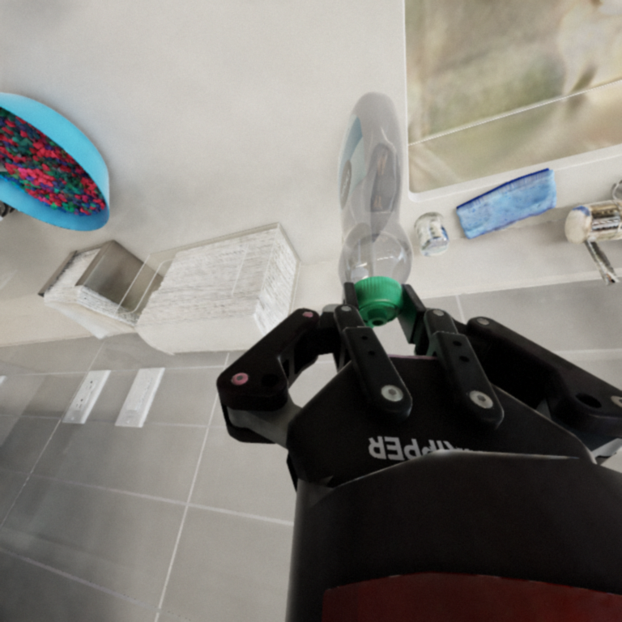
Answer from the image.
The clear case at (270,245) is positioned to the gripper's left.
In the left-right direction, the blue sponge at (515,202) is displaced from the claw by 8.8 inches right.
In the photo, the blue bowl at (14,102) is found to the left of the gripper.
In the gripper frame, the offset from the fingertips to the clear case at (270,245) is 4.9 inches left, 1.3 inches down and 9.2 inches forward.
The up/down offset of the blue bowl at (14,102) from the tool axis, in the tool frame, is 5.3 inches up.
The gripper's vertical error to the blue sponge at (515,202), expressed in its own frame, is 1.3 inches up.
